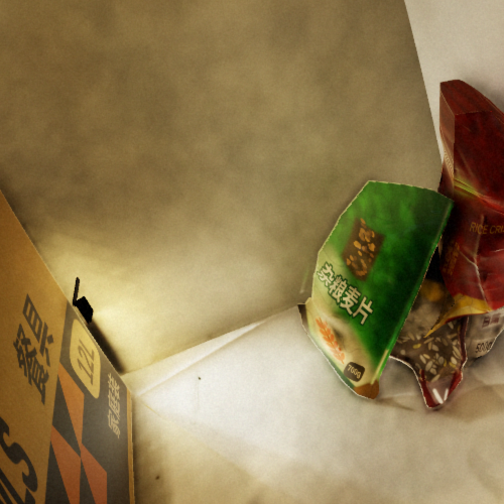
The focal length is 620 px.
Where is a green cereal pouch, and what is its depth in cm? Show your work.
Position in the image: (381, 279)
Edges: (331, 365), (404, 184)
Size in the image = √((404 - 331)² + (365 - 184)²) = 195 px
Actual size ≈ 21.9 cm
Distance from the camera = focal length · actual size / size in the image = 620 · 21.9 / 195 = 69.6 cm
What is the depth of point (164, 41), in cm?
58.4
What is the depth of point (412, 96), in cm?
68.6
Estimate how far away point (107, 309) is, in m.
0.757
